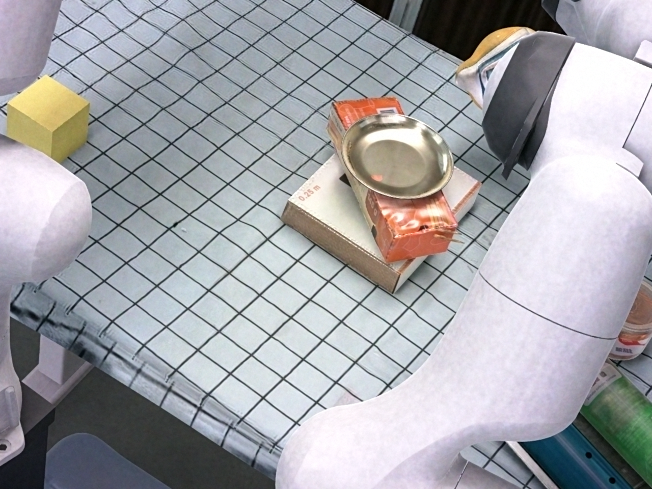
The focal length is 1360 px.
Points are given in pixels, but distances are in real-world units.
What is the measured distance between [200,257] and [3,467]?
357mm

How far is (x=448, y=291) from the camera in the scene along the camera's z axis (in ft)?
5.42

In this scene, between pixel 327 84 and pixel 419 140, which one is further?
pixel 327 84

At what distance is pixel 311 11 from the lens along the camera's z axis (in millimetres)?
1940

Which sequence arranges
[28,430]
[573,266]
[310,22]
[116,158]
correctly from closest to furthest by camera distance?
[573,266] < [28,430] < [116,158] < [310,22]

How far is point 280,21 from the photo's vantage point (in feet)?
6.28

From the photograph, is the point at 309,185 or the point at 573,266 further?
the point at 309,185

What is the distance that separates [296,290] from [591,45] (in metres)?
0.55

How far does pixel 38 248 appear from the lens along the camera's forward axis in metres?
1.10

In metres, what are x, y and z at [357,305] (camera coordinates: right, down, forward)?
(0.038, 0.073, 1.605)

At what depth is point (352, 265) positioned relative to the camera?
1641 mm

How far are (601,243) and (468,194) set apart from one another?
0.79 metres

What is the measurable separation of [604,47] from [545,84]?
118mm

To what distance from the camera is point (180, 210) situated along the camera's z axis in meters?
1.65

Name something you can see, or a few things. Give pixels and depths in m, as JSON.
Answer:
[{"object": "white box", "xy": [326, 203], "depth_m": 1.644}, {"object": "round metal plate", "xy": [379, 138], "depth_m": 1.651}]

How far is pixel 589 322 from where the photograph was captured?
3.040 ft

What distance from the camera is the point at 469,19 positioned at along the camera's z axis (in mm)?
2065

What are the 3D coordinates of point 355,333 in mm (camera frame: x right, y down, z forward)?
(34, 103, 1578)
